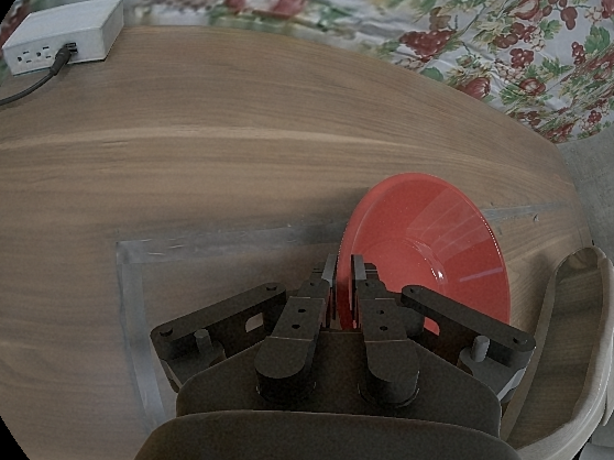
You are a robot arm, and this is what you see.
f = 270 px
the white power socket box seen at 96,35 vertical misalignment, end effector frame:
20.5 cm up
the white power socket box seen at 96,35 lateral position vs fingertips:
23.8 cm left
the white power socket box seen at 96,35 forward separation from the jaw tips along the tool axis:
2.5 cm
